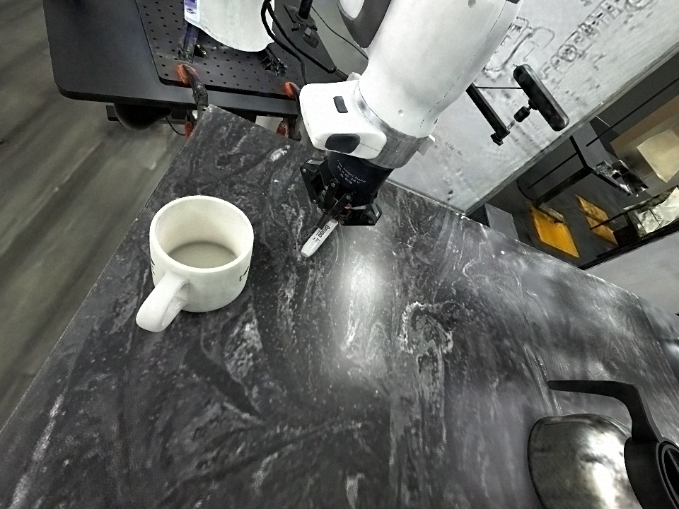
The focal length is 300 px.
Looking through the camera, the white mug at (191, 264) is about 39.0 cm away.
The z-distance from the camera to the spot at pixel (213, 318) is 37.3 cm.
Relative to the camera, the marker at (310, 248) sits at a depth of 45.4 cm.
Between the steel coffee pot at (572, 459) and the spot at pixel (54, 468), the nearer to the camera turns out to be the spot at pixel (54, 468).
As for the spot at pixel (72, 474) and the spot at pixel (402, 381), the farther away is the spot at pixel (402, 381).
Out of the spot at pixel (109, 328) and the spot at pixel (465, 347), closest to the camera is the spot at pixel (109, 328).
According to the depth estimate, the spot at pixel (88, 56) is 57.3 cm from the camera.
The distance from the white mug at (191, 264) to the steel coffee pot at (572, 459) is 56.9 cm.
